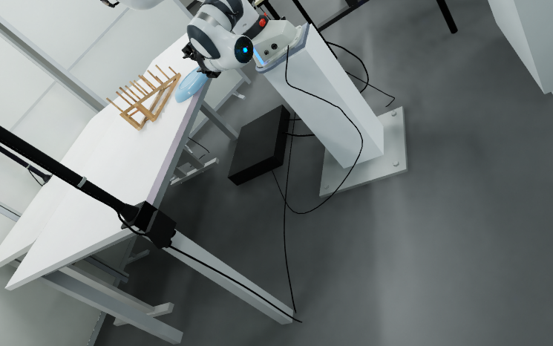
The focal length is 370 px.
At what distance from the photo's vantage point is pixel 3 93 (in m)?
2.263

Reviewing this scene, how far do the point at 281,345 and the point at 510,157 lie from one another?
3.428 ft

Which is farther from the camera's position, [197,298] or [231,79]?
[231,79]

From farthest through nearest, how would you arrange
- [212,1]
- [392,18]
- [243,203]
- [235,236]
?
[392,18], [243,203], [235,236], [212,1]

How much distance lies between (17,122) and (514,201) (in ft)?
8.481

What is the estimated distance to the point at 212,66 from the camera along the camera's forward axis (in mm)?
1105

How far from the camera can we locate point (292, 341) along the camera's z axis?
1371 mm

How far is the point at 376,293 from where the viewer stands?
1278mm

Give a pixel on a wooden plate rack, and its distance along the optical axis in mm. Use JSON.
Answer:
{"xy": [144, 119], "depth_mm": 1551}

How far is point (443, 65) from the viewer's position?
1792mm

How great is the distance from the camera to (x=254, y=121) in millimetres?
2525

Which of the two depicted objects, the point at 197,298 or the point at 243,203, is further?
the point at 243,203

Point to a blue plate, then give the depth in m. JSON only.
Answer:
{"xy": [180, 96], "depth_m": 1.380}

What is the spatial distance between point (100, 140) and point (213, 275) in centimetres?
111.1

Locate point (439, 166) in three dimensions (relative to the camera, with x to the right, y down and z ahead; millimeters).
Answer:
(625, -24, 1440)

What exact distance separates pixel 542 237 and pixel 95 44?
2.797 m

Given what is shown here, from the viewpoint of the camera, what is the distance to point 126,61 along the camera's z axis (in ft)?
9.066

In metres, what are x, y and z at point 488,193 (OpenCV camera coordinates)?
(0.702, 0.068, 1.249)

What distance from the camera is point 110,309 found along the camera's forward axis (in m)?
1.547
